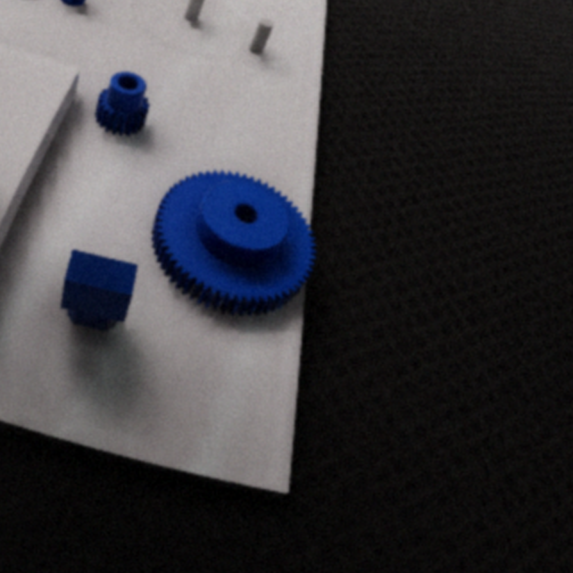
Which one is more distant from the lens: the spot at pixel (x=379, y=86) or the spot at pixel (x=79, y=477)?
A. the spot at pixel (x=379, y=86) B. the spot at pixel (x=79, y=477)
A. the spot at pixel (x=379, y=86)
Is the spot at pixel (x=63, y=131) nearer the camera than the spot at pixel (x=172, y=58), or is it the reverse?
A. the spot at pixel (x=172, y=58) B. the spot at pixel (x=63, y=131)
B. the spot at pixel (x=63, y=131)
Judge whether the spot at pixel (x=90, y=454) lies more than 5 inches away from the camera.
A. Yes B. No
A. Yes
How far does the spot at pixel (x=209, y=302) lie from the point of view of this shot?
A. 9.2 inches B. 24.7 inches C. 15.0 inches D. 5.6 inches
A. 9.2 inches
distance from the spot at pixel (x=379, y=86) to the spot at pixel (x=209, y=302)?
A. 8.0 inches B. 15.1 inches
A. 8.0 inches
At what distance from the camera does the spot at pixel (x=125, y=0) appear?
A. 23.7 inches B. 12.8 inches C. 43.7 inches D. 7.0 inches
B. 12.8 inches
